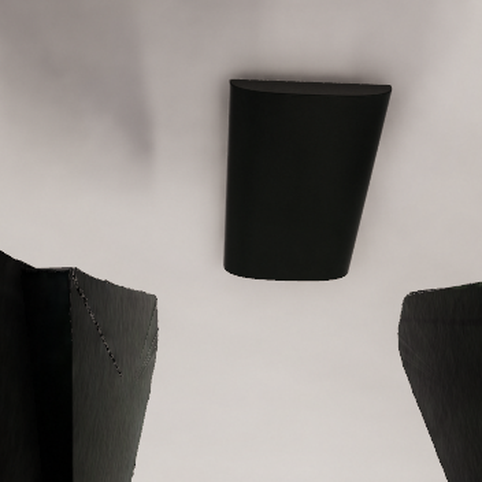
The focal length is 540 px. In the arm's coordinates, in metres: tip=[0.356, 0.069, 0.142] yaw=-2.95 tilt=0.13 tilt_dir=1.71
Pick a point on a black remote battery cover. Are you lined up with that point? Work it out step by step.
Black remote battery cover: pixel (284, 167)
Spot straight below the gripper: (271, 167)
Offset right in the picture ≈ 0.003 m
Offset up in the picture ≈ 0.000 m
Picture right, in the arm's axes = (cos(yaw), sin(yaw)) = (cos(-2.95), sin(-2.95)) = (-0.982, -0.190)
Picture up, in the arm's axes = (-sin(yaw), cos(yaw)) = (0.190, -0.982)
Move = offset right · picture right + offset up · picture up = 0.003 · (-0.982, -0.190) + 0.000 · (0.190, -0.982) = (-0.003, -0.001) m
Goal = tip + move = (0.356, 0.069) + (-0.003, -0.001) = (0.353, 0.068) m
Distance to move = √((-0.003)² + (-0.001)²) = 0.003 m
Lined up (within 0.02 m)? 0.003 < 0.02, so yes
